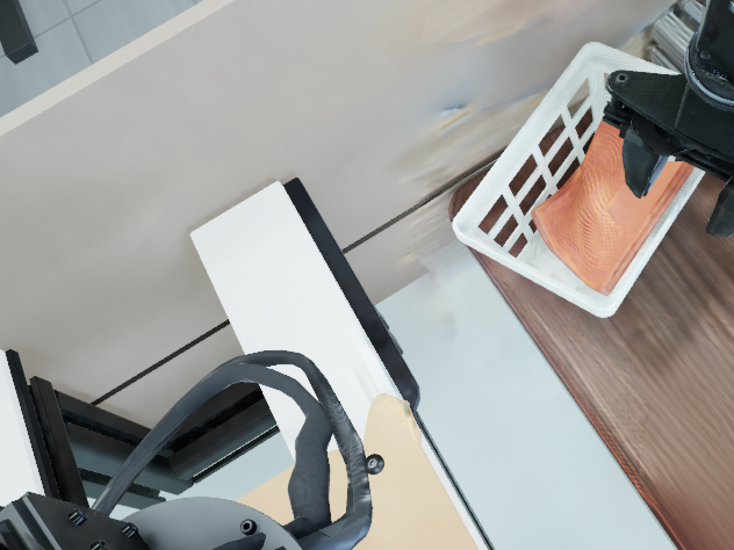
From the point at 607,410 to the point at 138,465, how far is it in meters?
0.236

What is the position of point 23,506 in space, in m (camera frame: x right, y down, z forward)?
(-0.086, 0.060, 0.201)

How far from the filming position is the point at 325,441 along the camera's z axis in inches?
10.03

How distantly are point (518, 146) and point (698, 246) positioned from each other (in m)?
0.122

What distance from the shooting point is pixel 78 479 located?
418 millimetres

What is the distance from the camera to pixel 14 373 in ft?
1.346

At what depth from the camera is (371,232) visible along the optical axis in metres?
0.487

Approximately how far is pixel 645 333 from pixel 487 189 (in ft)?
0.399

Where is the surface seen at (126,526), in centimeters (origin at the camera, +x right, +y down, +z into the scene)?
(-7.0, 7.5, 23.0)

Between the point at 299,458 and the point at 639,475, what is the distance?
0.208 metres

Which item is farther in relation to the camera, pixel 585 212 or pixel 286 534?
pixel 585 212

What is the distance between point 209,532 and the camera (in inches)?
9.11

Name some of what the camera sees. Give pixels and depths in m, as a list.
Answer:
- white basket (542, 259): 0.438 m

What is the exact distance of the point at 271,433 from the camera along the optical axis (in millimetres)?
538

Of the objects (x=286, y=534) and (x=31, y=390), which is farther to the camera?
(x=31, y=390)

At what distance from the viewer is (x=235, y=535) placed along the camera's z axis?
22.8 cm

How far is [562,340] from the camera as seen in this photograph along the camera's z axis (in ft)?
1.356
